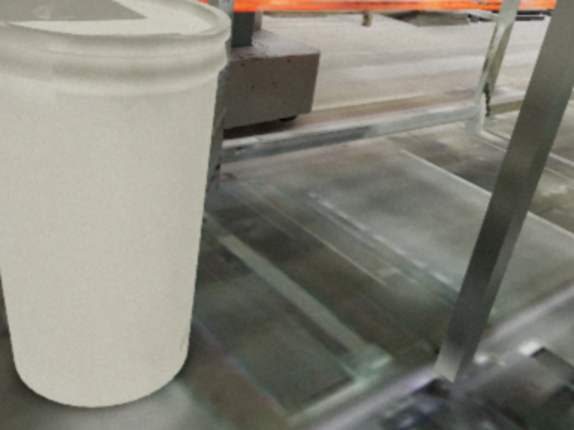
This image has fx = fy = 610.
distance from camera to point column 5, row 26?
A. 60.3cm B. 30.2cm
A
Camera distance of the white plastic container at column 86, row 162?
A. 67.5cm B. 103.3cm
A
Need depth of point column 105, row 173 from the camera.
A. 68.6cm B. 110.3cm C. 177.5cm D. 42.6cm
A
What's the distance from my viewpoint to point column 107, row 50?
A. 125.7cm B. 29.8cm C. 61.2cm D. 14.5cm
C
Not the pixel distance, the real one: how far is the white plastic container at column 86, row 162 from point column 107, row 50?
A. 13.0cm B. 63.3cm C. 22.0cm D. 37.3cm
A
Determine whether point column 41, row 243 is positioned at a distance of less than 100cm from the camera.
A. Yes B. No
A
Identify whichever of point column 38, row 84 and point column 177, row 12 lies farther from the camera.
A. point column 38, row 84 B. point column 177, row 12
B
